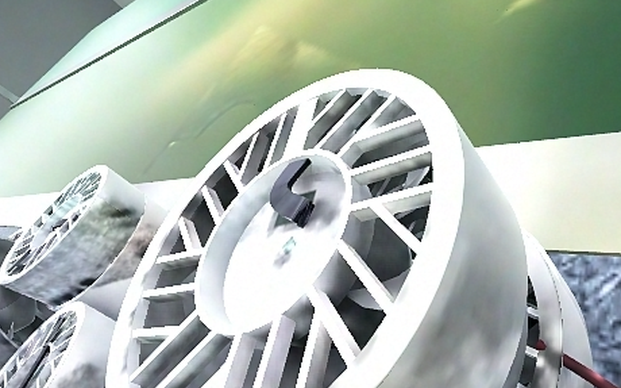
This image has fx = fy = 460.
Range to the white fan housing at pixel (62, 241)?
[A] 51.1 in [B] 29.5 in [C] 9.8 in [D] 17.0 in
C
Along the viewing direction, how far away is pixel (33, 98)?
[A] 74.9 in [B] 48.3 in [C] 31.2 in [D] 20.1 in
A
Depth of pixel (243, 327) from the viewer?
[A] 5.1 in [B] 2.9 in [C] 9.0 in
B
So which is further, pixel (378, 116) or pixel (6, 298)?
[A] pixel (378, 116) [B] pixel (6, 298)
B
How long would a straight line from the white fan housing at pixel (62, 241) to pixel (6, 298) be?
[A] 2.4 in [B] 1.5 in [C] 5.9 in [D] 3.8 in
A
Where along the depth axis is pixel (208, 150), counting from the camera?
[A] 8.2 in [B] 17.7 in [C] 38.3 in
B
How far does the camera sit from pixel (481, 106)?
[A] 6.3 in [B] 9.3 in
B
